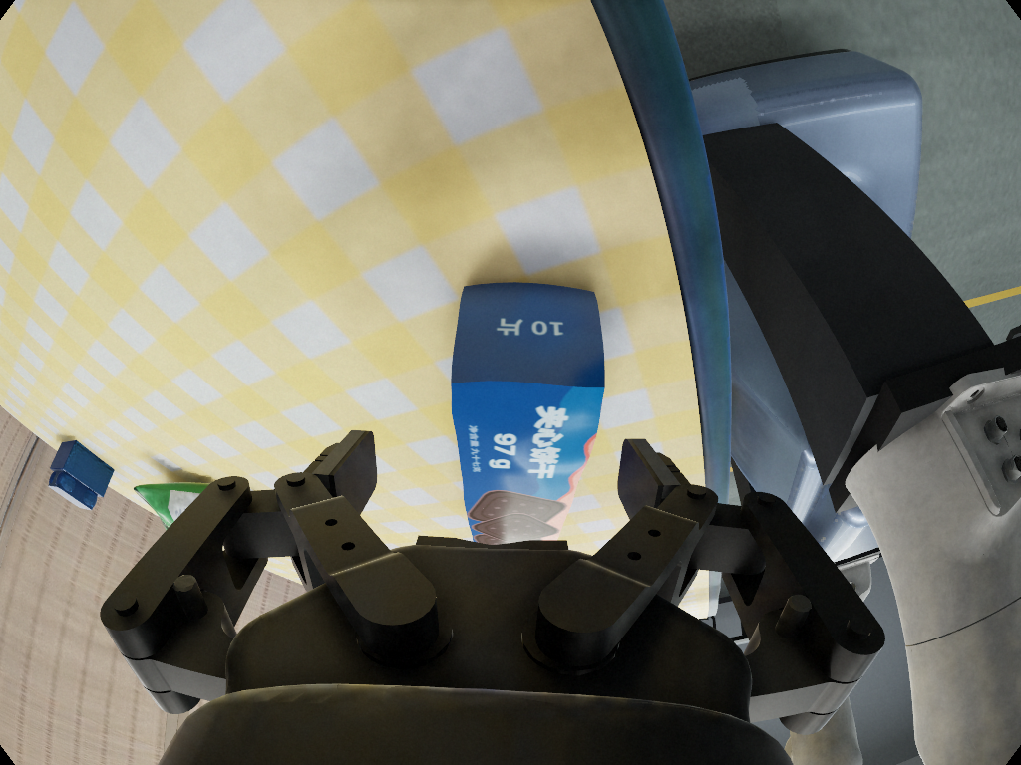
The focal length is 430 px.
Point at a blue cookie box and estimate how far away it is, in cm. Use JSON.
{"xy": [543, 372], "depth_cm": 13.0}
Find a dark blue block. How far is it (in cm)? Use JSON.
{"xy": [92, 480], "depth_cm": 31.4}
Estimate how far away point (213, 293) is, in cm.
15.9
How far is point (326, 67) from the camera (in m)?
0.09
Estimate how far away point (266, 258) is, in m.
0.15
